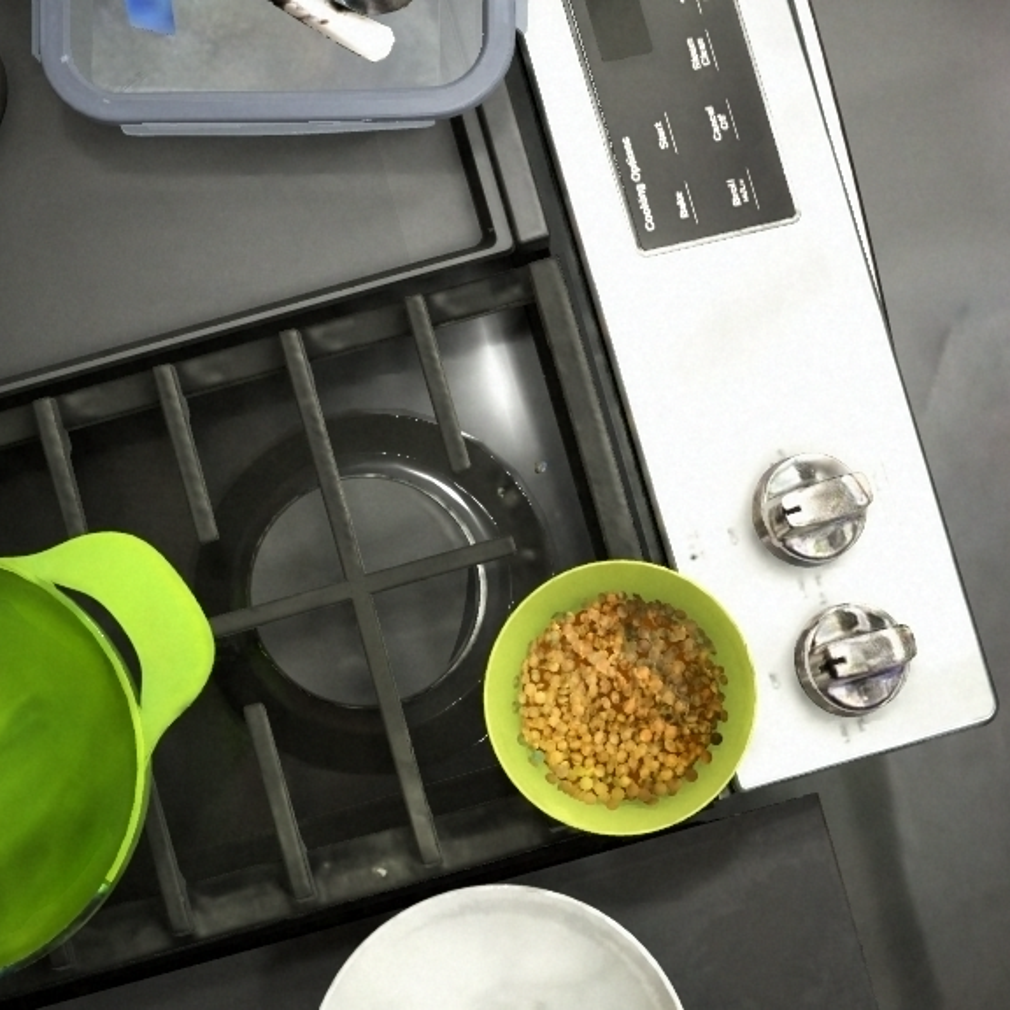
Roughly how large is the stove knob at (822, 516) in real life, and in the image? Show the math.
Real span ≈ 5.3 cm
Opposite edges: (757, 483), (860, 535)
Apparent span = √((860 - 757)² + (535 - 483)²) = 115 px
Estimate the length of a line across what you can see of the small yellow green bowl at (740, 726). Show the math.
Real span ≈ 11.9 cm
Opposite edges: (620, 561), (620, 834)
Apparent span = 834 - 561 = 273 px
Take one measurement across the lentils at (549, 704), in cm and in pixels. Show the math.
Real span ≈ 3.9 cm
Opposite edges: (539, 750), (559, 664)
Apparent span = √((559 - 539)² + (750 - 664)²) = 88 px
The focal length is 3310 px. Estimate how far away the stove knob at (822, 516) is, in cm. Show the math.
Distance from the camera = focal length × real span / apparent span = 3310 × 5.3 / 115 = 152.5 cm
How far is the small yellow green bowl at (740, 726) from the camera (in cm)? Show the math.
Distance from the camera = focal length × real span / apparent span = 3310 × 11.9 / 273 = 144.3 cm
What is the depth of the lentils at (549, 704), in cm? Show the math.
Distance from the camera = focal length × real span / apparent span = 3310 × 3.9 / 88 = 146.7 cm
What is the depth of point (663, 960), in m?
1.570
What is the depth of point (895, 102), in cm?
246.7
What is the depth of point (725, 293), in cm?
153.6
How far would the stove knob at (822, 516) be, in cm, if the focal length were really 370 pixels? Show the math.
Distance from the camera = focal length × real span / apparent span = 370 × 5.3 / 115 = 17.1 cm
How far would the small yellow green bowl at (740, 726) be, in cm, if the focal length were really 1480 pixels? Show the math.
Distance from the camera = focal length × real span / apparent span = 1480 × 11.9 / 273 = 64.5 cm
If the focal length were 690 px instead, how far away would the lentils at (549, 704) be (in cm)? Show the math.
Distance from the camera = focal length × real span / apparent span = 690 × 3.9 / 88 = 30.6 cm
